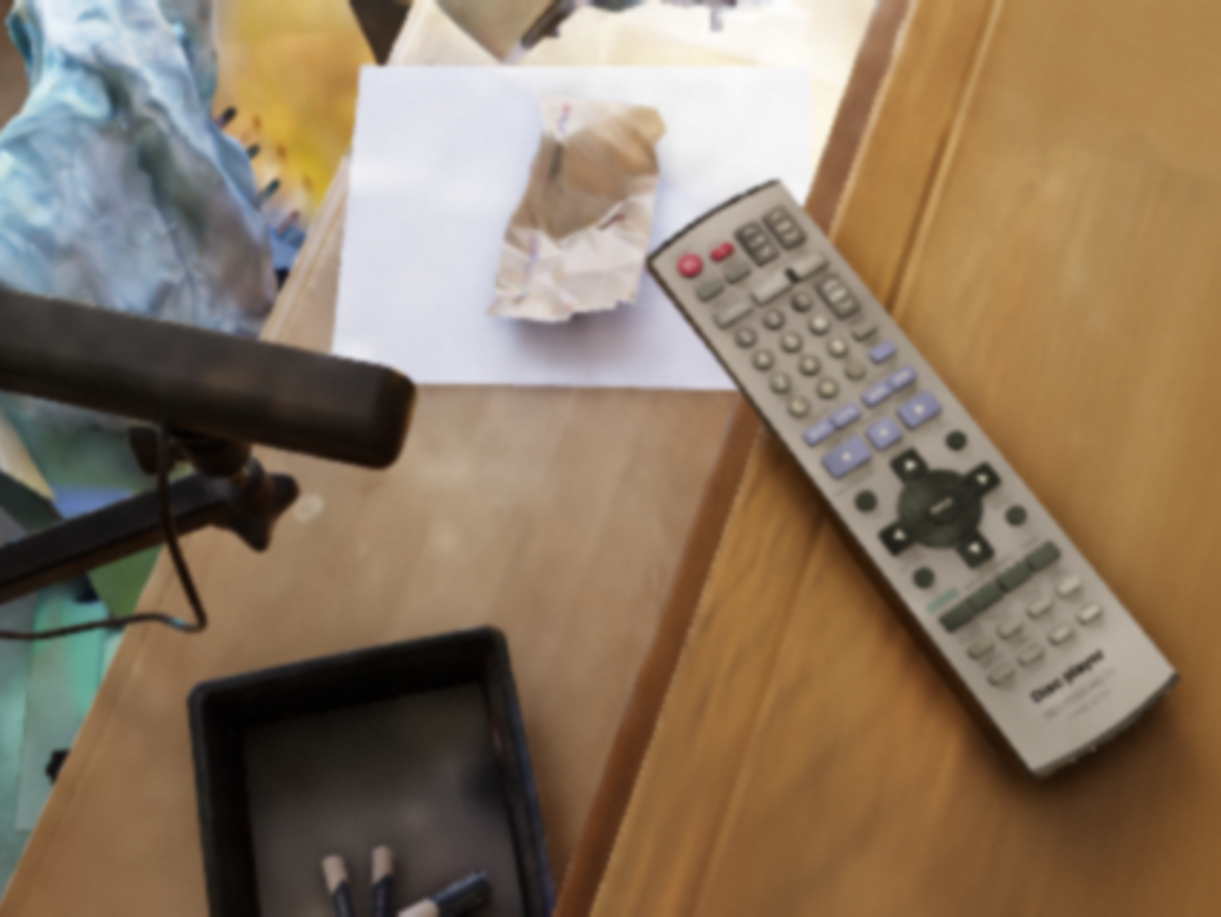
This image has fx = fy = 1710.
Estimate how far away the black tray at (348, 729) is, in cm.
86.8
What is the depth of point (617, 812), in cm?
53.8
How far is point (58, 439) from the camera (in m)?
1.044
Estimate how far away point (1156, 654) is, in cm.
46.8
